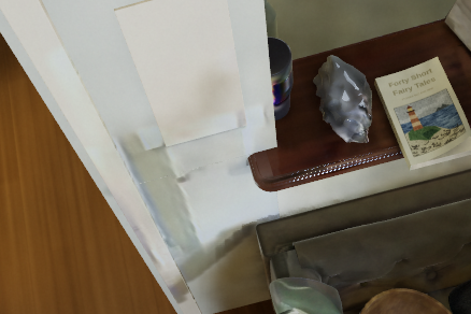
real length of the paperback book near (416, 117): 20 centimetres
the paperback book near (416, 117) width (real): 13 centimetres
